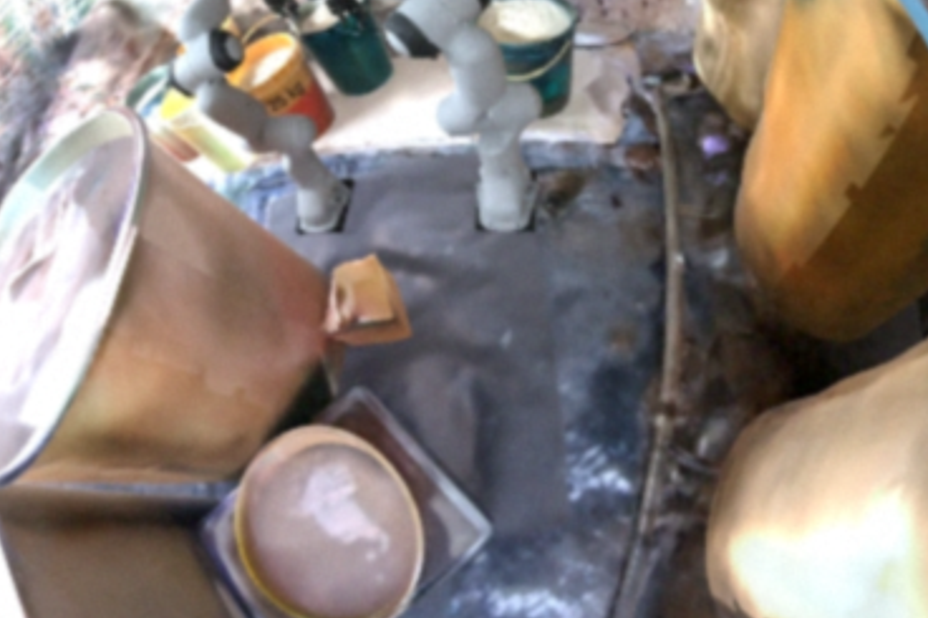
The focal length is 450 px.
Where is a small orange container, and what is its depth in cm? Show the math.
Pixel: (374, 296)
Edge pixels: (345, 262), (368, 342)
Apparent span = √((368 - 345)² + (342 - 262)²) = 83 px
True span ≈ 23.3 cm
Depth = focal length × true span / apparent span = 450 × 23.3 / 83 = 126.3 cm
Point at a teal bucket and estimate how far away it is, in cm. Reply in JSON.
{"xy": [553, 87], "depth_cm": 118.1}
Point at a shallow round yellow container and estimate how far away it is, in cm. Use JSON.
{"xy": [341, 525], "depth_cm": 88.7}
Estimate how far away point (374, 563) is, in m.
0.845
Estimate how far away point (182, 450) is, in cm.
83.5
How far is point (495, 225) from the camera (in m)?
1.239
